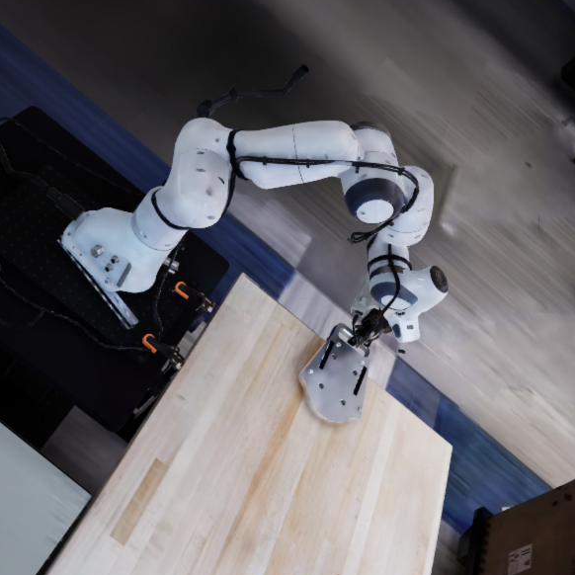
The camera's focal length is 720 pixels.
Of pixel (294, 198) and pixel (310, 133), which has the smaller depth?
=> pixel (310, 133)
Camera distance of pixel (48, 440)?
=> 2.11 meters
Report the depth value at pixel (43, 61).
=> 3.02 meters
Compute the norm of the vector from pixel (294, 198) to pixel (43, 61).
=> 1.32 meters
